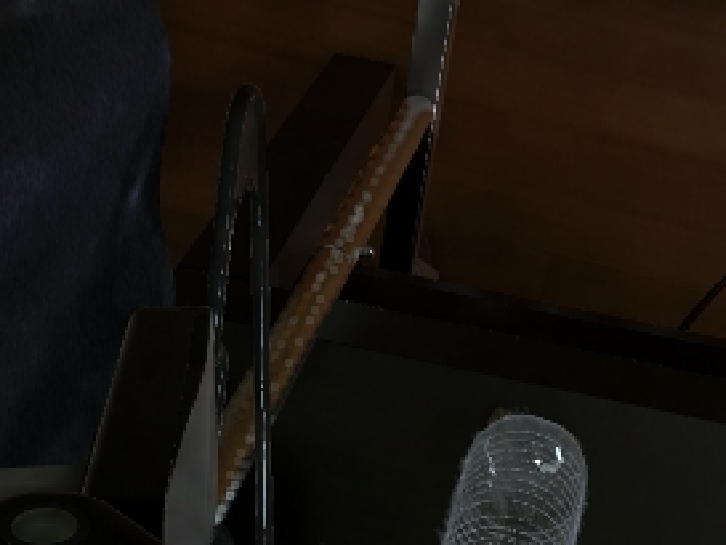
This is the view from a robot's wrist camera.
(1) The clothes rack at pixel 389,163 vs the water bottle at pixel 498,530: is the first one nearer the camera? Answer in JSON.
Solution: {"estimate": false}
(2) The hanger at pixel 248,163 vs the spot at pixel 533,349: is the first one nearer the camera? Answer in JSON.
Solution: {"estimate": true}
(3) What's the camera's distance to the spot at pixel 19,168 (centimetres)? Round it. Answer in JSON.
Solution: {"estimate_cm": 55}
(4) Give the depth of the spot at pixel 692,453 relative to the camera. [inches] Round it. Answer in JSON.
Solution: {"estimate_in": 35}
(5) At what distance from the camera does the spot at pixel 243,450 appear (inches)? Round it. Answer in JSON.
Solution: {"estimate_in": 31}
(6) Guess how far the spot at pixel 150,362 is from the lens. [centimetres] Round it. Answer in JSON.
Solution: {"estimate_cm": 14}
